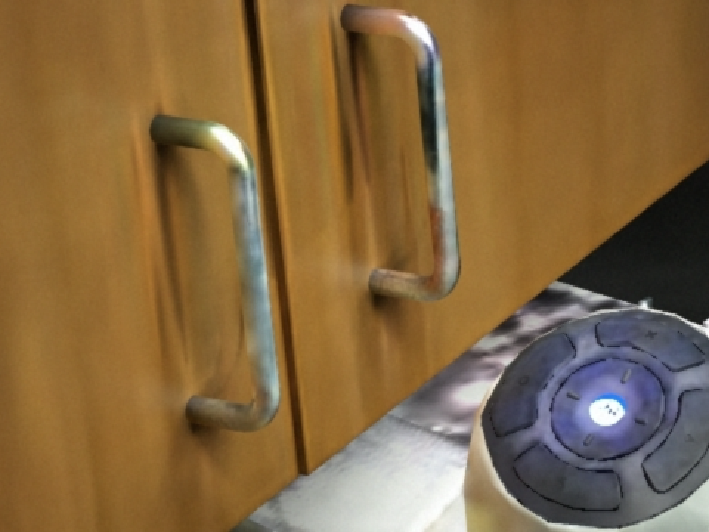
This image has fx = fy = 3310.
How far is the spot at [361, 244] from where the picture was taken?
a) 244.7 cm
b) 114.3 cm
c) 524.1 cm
b)
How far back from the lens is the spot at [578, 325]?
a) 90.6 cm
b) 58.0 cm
a)
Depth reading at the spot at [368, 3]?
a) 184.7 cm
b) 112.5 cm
b)
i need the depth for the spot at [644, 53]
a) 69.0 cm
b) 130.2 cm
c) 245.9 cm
b)
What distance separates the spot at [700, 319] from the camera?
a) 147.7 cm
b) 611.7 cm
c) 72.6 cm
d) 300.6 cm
a)
